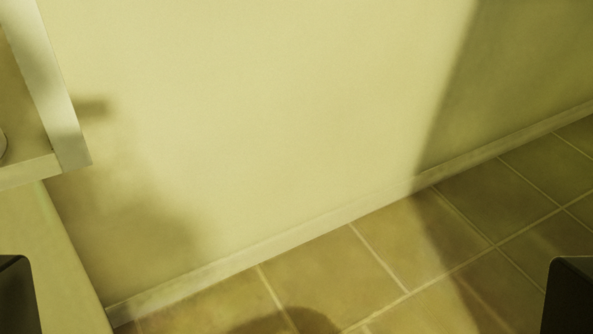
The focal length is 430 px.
L/R offset from the fingertips to point (x=55, y=85) (mm; use signs: + is right) = -96
estimated depth of point (x=10, y=130) (mm) = 200
point (x=69, y=120) axial distance ahead of gripper (mm) = 106
sideways move to point (x=10, y=130) (mm; positive means right) = -133
required lateral move for point (x=69, y=120) = left
gripper advance to level with point (x=55, y=85) (mm) = 97
Hand cam up/down from the tool axis for point (x=69, y=120) = up
